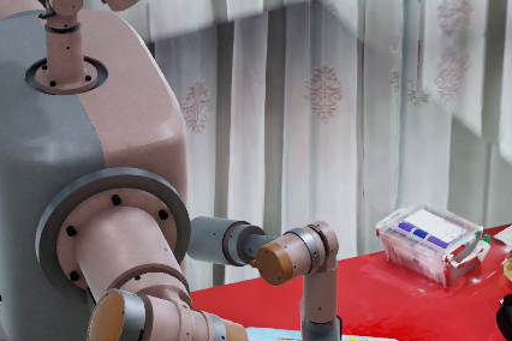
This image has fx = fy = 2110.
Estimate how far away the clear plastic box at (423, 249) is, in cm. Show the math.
Real span ~ 10.8 cm
Opposite edges: (413, 271), (443, 209)
Span in the image = sqrt((443 - 413)**2 + (271 - 209)**2) = 69 px
Depth = focal length * real span / span in the image = 2110 * 10.8 / 69 = 330.3 cm
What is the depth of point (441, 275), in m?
3.106
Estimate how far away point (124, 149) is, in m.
2.236
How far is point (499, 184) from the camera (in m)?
3.286
